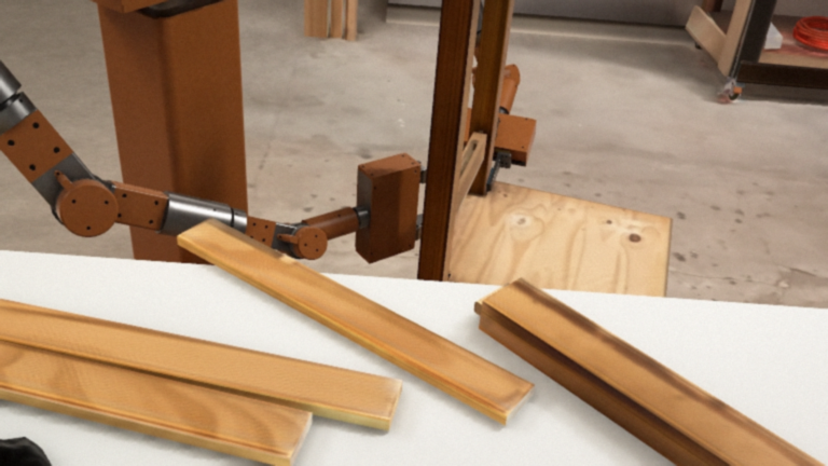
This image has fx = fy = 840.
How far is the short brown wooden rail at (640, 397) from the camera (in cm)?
59.4
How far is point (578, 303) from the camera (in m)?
0.677
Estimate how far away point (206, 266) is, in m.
0.683
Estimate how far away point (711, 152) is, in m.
2.780
